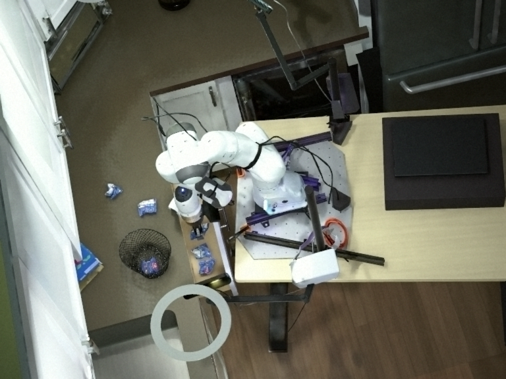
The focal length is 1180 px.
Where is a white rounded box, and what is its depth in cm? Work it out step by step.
Position in the image: (319, 270)
Endpoints: (289, 263), (334, 250)
Span in the image = sqrt((334 - 289)^2 + (263 - 250)^2) = 47 px
Physical span: about 16.8 cm
Depth = focal length * physical span / span in the image = 1180 * 16.8 / 47 = 421.8 cm
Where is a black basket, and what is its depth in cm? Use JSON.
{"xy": [147, 275], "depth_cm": 436.5}
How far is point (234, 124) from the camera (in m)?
5.24
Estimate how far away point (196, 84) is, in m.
4.84
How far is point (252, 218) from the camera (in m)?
4.51
